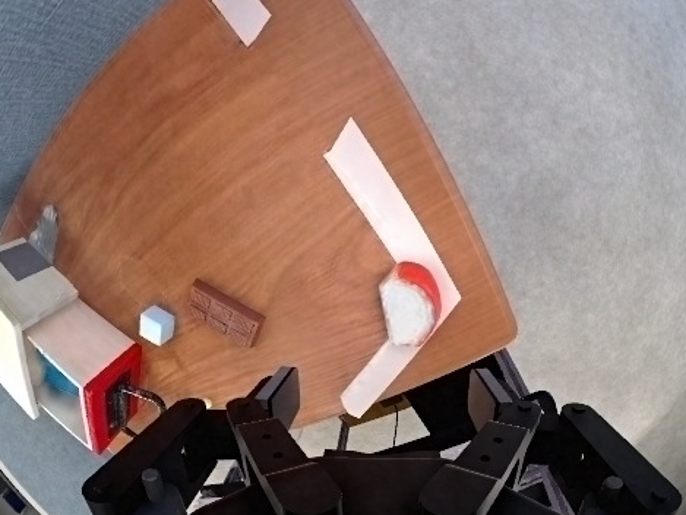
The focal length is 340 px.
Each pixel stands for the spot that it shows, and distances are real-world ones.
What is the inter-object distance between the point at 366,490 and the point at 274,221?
204 millimetres

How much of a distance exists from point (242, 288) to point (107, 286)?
0.162 meters

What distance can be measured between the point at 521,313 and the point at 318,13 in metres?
0.970

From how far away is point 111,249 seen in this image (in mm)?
274

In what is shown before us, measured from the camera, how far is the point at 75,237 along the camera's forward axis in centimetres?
27.9

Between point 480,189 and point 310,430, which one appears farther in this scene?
point 310,430

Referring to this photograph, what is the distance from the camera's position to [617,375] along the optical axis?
0.916 meters

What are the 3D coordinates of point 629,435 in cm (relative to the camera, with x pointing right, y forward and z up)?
(128.8, 98.4, -81.9)

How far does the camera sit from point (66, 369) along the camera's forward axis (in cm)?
22.2

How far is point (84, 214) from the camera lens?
27.0cm

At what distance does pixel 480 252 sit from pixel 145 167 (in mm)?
276

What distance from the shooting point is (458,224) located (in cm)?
22.3

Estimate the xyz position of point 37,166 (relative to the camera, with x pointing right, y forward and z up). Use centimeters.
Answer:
(-35.3, 26.6, 10.5)

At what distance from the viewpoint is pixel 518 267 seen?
87.5cm

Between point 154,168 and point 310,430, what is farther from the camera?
point 310,430

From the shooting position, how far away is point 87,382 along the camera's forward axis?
0.226m
